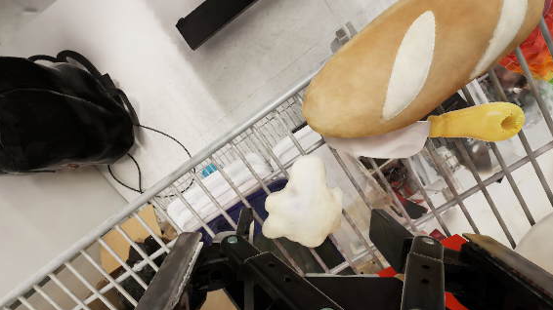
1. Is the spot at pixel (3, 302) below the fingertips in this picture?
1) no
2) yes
2)
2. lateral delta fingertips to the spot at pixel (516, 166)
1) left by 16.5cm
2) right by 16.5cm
2)
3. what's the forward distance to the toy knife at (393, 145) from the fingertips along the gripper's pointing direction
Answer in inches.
0.8in.
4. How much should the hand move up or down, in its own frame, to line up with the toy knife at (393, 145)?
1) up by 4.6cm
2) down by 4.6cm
1)
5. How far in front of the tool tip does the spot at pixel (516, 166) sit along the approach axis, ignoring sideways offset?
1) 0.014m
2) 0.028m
2)
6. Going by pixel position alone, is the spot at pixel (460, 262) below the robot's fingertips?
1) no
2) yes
2)
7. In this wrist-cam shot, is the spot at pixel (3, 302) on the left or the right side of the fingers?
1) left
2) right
1)
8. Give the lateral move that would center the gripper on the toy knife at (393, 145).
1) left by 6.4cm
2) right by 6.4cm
2)
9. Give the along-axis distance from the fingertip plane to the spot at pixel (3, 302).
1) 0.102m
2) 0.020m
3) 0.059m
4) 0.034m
2)
